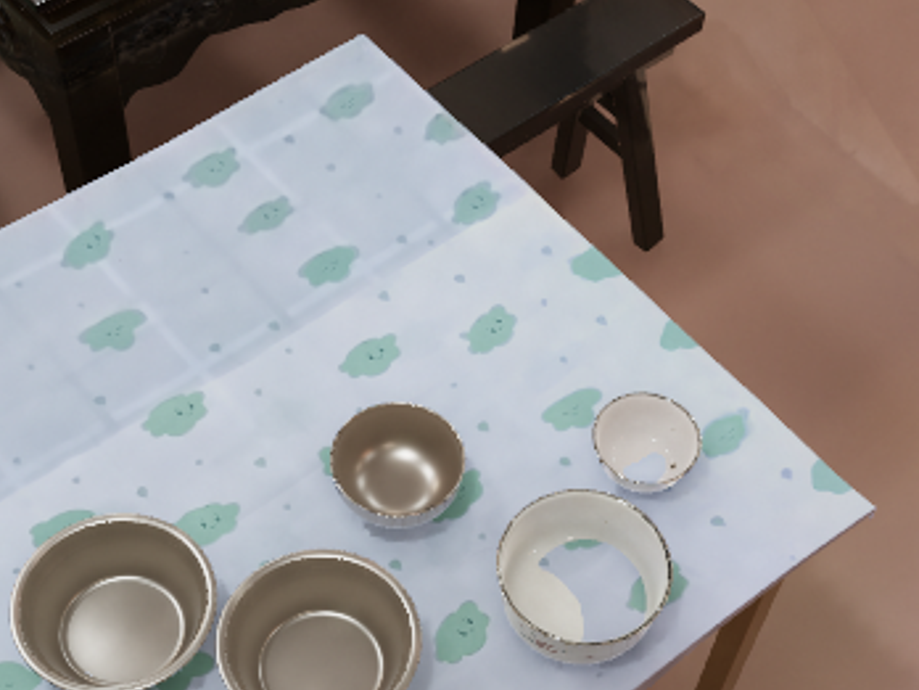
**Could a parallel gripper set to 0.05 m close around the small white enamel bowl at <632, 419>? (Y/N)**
N.

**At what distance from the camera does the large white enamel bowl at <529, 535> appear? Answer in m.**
1.5

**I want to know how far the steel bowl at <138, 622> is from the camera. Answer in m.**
1.5

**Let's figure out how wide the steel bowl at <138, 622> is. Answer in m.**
0.2

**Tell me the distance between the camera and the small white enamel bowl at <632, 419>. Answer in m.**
1.6

